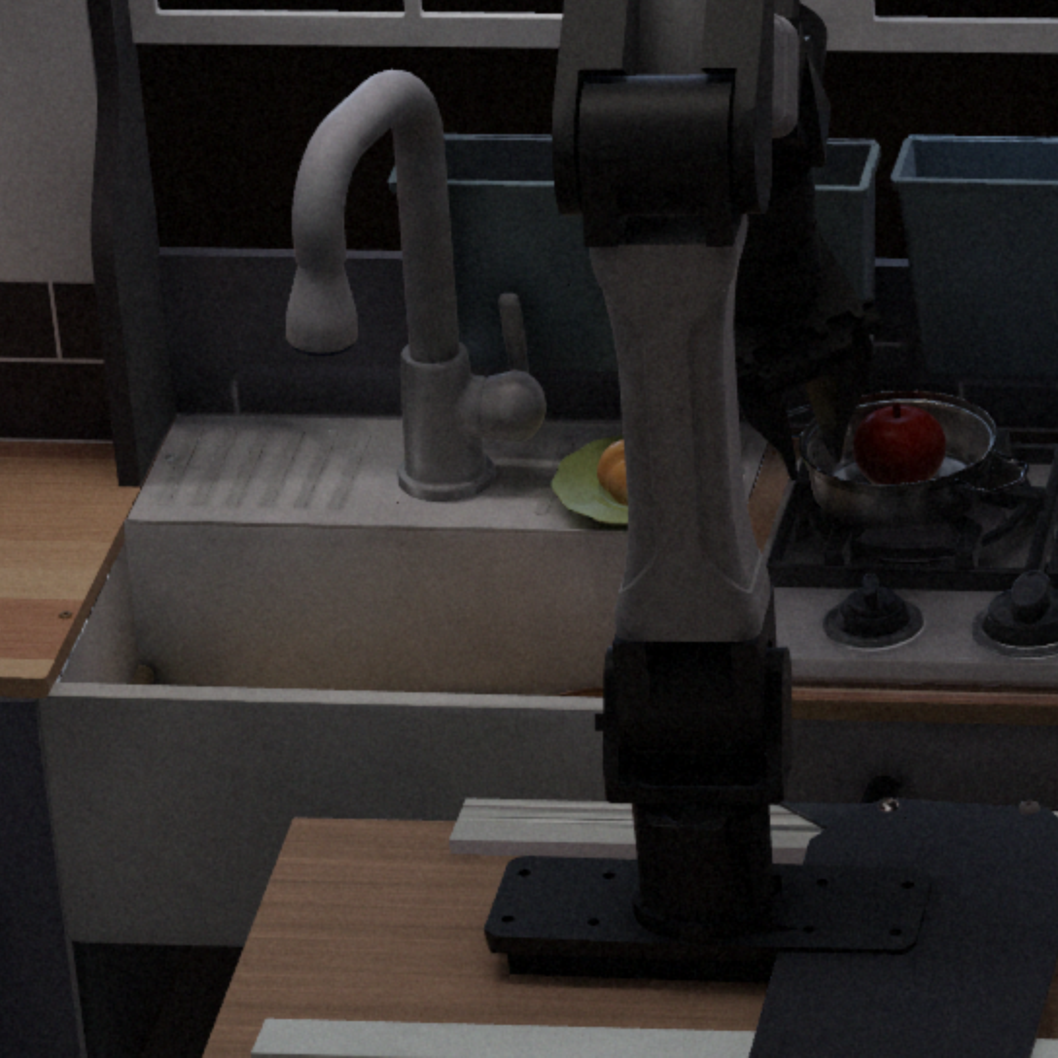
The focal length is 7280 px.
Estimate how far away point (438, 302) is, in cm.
370.8
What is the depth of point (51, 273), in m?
3.788
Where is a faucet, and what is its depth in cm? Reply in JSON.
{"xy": [358, 125], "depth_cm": 359.0}
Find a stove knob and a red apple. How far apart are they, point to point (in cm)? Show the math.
Stove knob: pixel (862, 603), depth ~ 356.8 cm
Red apple: pixel (878, 442), depth ~ 363.3 cm
Difference in the image plane ~ 8.0 cm
Depth difference = 363.3 - 356.8 = 6.5 cm
Straight-line distance = sqrt(difference in the image plane**2 + depth difference**2) = sqrt(8.0**2 + 6.5**2) = 10.3 cm
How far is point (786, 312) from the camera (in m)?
3.558
